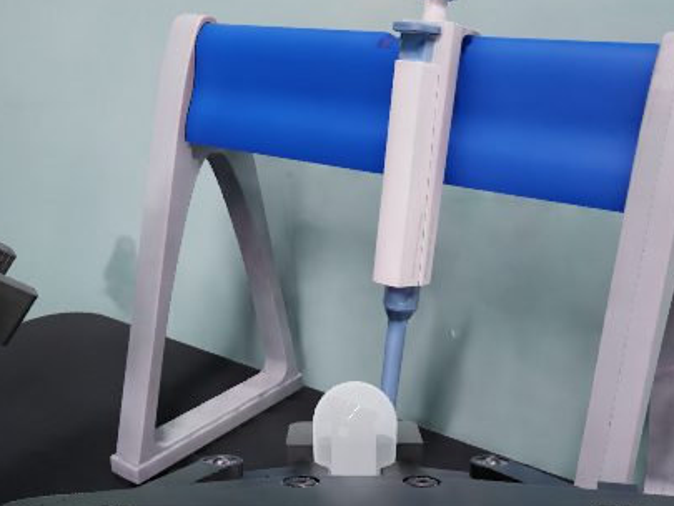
Distance from camera to the point at (609, 386): does it exceed 600 mm?
A) Yes
B) No
B)
Camera distance of the point at (82, 99)?
A) 310 mm
B) 707 mm
C) 205 mm
D) 468 mm
B)
Which of the point at (530, 491) and the long plastic dropper at (350, 428) is at the greater distance from the camera?
A) the long plastic dropper at (350, 428)
B) the point at (530, 491)
A)
How much is the distance from the point at (530, 491) to the long plastic dropper at (350, 428)?
A) 56 mm
B) 82 mm
C) 26 mm
D) 38 mm
D)
